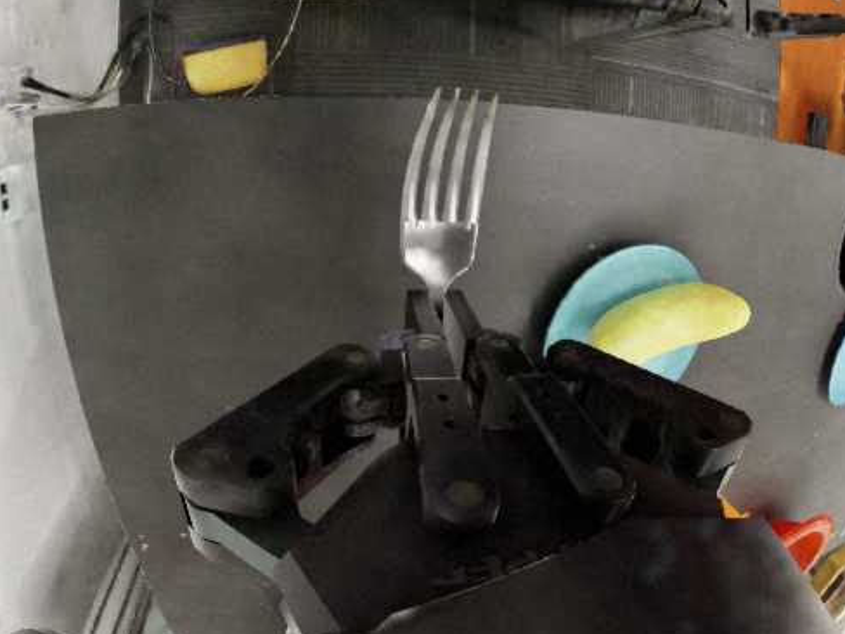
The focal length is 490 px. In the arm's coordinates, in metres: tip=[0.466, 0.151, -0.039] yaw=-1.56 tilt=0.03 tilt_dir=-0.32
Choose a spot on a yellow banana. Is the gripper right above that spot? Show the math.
Yellow banana: at (632, 331)
Going straight down, the gripper lands at: (412, 272)
Error right in the image: about 0.098 m
Error up in the image: about -0.017 m
Image right, in the arm's axes = (cos(yaw), sin(yaw)) = (cos(-1.56), sin(-1.56)) = (0.011, -1.000)
Image up, in the arm's axes = (-sin(yaw), cos(yaw)) = (1.000, 0.011)
Move = error right * image right + error up * image up = 0.098 * (0.011, -1.000) + (-0.017) * (1.000, 0.011) = (-0.016, -0.098) m
New position = tip + move = (0.466, 0.151) + (-0.016, -0.098) = (0.450, 0.053) m
Length of the move = sqrt((-0.016)^2 + (-0.098)^2) = 0.099 m
Lined up (within 0.02 m)? 0.099 >= 0.02, so no
